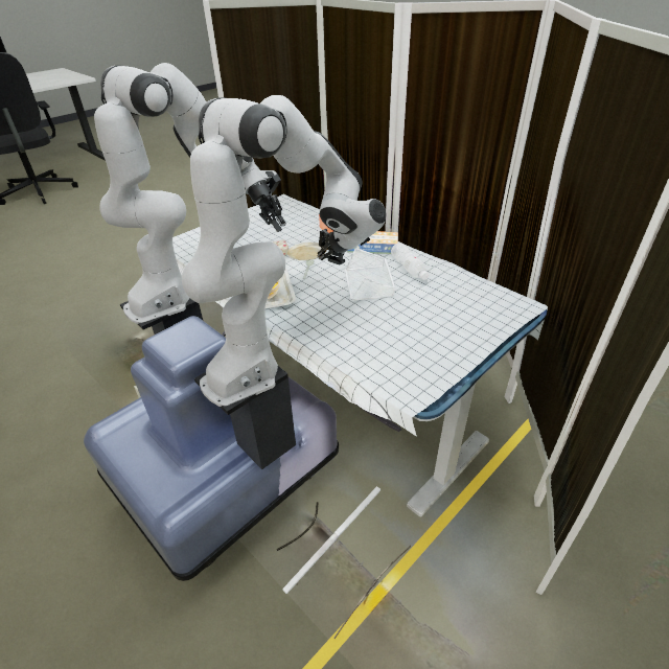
larger camera distance the clear plastic bottle located at <396, 252> or pixel <184, 409>:
the clear plastic bottle located at <396, 252>
larger camera distance the white wire mesh basket located at <366, 285> or pixel <529, 395>:
pixel <529, 395>
larger camera distance pixel <212, 203> or pixel <174, 326>:
pixel <174, 326>
larger camera distance pixel <235, 236> or pixel <608, 112>:
pixel <608, 112>
distance camera to pixel <222, 45>:
6.8 ft
